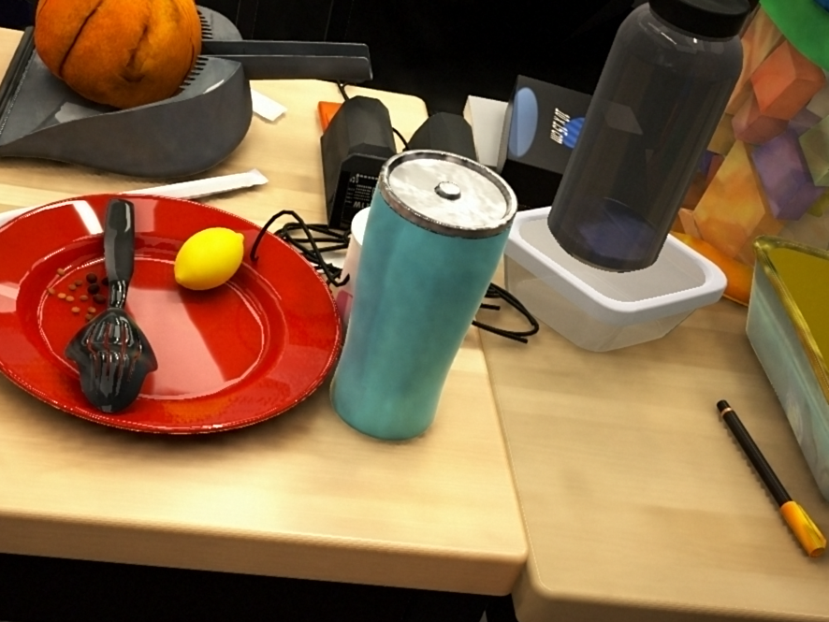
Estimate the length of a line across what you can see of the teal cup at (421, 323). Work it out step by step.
Physical size ≈ 7.5 cm
Edges: (351, 302), (464, 336)
Size in the image = √((464 - 351)² + (336 - 302)²) = 118 px
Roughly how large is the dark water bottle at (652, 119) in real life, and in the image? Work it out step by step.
Physical size ≈ 18.6 cm
Edges: (597, 269), (686, 31)
Size in the image = √((686 - 597)² + (269 - 31)²) = 254 px
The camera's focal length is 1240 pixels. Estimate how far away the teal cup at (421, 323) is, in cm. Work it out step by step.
Depth = focal length · physical size / size in the image = 1240 · 7.5 / 118 = 78.8 cm
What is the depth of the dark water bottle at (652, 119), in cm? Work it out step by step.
Depth = focal length · physical size / size in the image = 1240 · 18.6 / 254 = 90.8 cm
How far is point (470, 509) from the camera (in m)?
0.806
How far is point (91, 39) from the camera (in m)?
1.013
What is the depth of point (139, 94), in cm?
104.5
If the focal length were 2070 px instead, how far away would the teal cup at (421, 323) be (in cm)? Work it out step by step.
Depth = focal length · physical size / size in the image = 2070 · 7.5 / 118 = 131.6 cm
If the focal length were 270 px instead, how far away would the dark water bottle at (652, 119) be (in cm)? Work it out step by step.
Depth = focal length · physical size / size in the image = 270 · 18.6 / 254 = 19.8 cm
